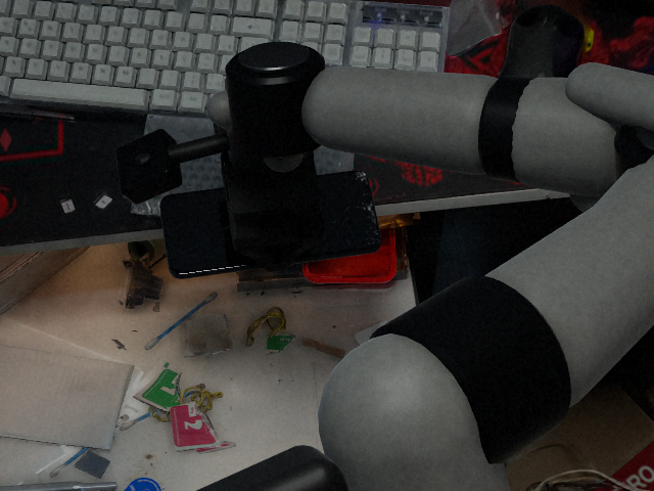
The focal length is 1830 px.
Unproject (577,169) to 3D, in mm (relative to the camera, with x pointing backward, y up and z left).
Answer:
(-1074, 45, -147)

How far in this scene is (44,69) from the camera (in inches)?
60.93

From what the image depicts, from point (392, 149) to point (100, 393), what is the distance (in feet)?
1.710

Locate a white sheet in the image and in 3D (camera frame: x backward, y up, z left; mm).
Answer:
(76, 400), at (-1555, -131, 213)

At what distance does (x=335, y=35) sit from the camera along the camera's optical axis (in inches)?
61.42

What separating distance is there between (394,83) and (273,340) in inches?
19.92

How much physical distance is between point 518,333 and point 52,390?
76.5cm

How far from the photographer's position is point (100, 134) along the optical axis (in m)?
1.526

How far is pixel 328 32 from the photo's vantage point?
1.561 meters

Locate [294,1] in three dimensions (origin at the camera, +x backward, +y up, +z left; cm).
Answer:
(-157.5, 21.0, 2.8)

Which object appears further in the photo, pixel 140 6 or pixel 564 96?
pixel 140 6

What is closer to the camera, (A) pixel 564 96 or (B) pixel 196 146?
(A) pixel 564 96

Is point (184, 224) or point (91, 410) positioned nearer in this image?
point (184, 224)

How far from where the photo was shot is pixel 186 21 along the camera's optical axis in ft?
5.173

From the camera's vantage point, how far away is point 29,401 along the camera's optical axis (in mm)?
1555

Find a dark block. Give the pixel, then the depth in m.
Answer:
(150, 286), 1.613 m

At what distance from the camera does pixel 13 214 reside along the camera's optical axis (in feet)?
4.865

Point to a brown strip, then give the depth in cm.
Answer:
[339, 354], 158.4 cm

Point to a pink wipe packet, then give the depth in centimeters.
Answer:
[189, 425], 153.9 centimeters

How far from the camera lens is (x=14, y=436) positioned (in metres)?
1.537
